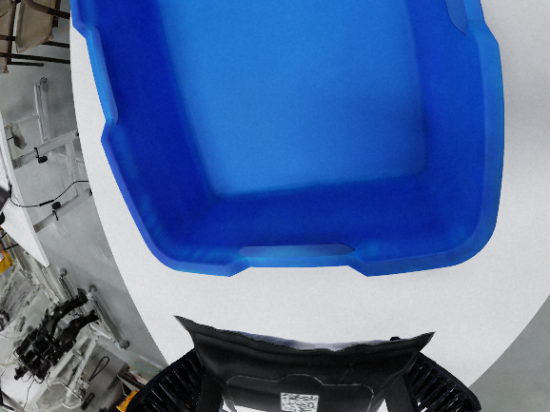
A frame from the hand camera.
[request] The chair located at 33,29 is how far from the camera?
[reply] 0.619 m
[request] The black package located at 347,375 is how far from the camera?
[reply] 0.078 m
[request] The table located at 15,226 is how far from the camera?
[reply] 0.757 m
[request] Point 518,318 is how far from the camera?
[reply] 0.215 m
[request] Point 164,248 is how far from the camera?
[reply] 0.201 m
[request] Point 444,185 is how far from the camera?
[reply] 0.148 m
